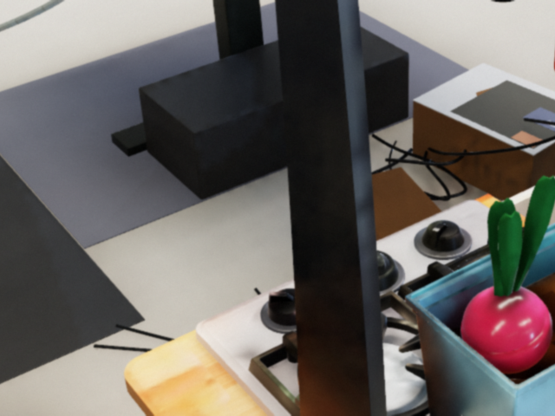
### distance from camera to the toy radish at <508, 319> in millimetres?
approx. 656 mm

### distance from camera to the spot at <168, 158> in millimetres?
approx. 2145 mm

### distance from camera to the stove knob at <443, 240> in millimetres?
approx. 958 mm

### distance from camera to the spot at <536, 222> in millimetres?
approx. 659 mm

